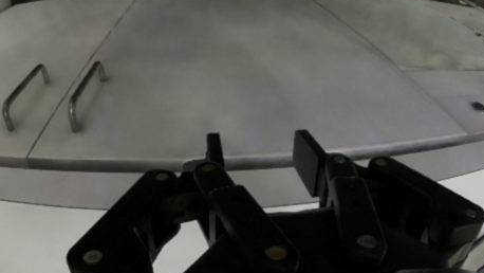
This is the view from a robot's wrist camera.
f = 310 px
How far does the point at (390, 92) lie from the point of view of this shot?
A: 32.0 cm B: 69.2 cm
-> A
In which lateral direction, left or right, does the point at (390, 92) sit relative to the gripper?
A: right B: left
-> A
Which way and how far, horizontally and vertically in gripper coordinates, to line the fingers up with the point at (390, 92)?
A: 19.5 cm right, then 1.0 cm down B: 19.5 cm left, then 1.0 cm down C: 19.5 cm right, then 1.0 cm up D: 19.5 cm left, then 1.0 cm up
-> A
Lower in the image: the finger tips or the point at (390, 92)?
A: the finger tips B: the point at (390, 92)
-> A
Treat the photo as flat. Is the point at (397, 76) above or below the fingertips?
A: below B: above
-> B
